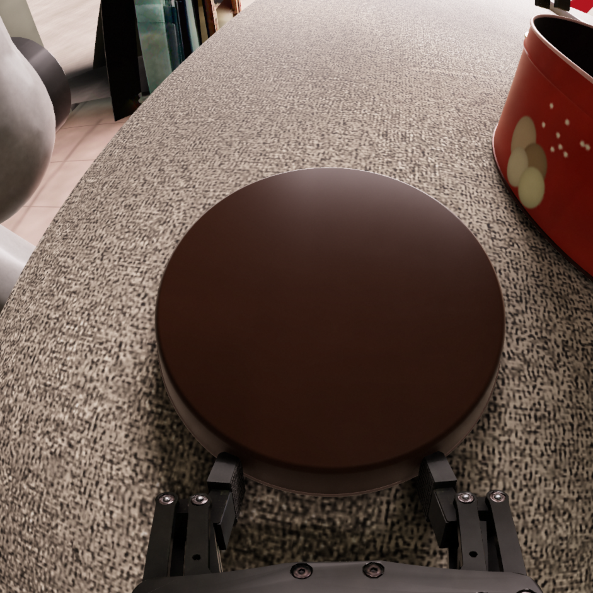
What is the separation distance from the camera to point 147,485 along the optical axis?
0.425 ft

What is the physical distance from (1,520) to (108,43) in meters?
1.940

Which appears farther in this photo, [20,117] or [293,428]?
[20,117]

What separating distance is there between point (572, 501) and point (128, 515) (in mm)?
182

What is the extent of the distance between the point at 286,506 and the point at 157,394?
70 mm

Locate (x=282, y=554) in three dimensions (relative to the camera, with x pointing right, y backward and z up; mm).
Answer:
(-7, -114, -92)

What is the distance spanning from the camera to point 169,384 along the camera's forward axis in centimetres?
13.4

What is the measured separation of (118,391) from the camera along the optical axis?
0.151 m

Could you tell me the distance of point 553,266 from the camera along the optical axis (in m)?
0.172

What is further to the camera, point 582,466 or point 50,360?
point 50,360

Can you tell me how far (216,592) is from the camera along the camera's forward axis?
2.44 inches

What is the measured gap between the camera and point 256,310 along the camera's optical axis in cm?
14.3

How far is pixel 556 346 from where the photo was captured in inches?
5.85

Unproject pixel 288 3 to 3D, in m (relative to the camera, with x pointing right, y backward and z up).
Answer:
(-0.019, -0.424, 0.409)

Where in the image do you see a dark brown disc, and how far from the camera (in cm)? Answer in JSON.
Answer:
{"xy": [378, 375], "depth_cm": 12.6}

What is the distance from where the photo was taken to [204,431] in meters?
0.126

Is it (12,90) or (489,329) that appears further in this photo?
(12,90)

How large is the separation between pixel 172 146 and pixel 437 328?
0.208m
